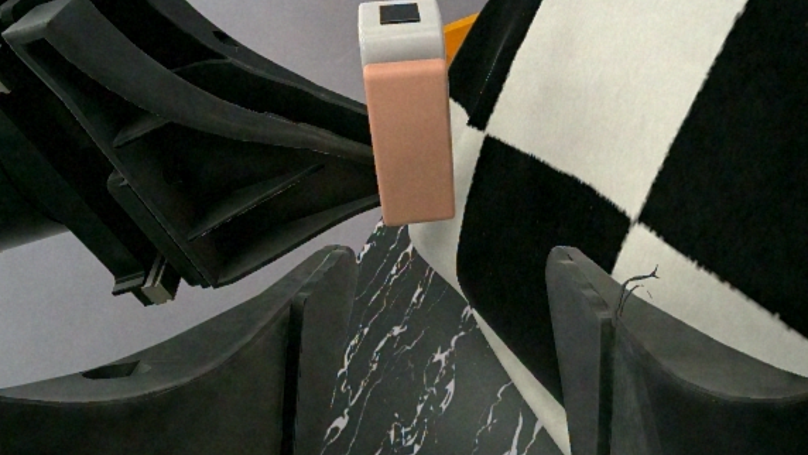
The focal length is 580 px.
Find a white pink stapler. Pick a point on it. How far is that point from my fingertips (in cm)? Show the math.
Where the fingertips would meet: pixel (458, 242), depth: about 13.9 cm
White pink stapler: pixel (397, 57), depth: about 17.0 cm
Ahead = object depth - fingertip depth = 17.0 - 13.9 = 3.1 cm
Right of the fingertips: about -1.9 cm
Down from the fingertips: about -5.0 cm
Total distance = sqrt(ahead^2 + right^2 + down^2) = sqrt(3.1^2 + (-1.9)^2 + (-5.0)^2) = 6.2 cm
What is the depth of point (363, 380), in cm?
56.3
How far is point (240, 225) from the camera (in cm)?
21.1
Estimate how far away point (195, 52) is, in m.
0.197
